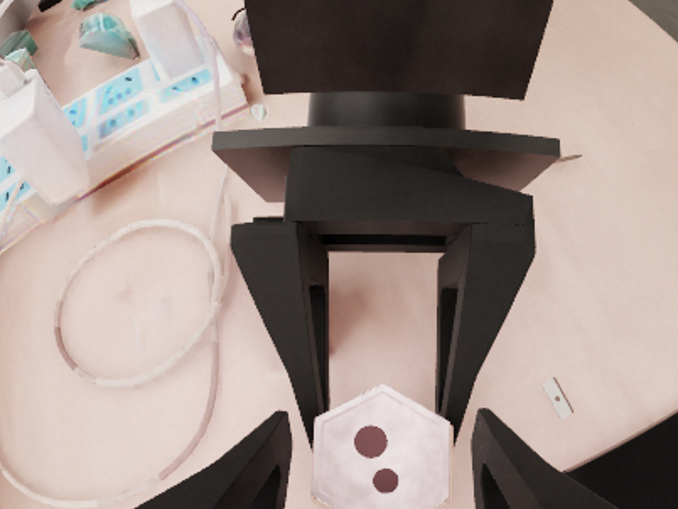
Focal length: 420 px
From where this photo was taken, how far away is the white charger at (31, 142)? Approx. 161 mm
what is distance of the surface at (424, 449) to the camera Approx. 112 mm
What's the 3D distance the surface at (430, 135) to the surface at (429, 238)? Approx. 50 mm
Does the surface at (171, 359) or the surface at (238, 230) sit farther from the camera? The surface at (171, 359)
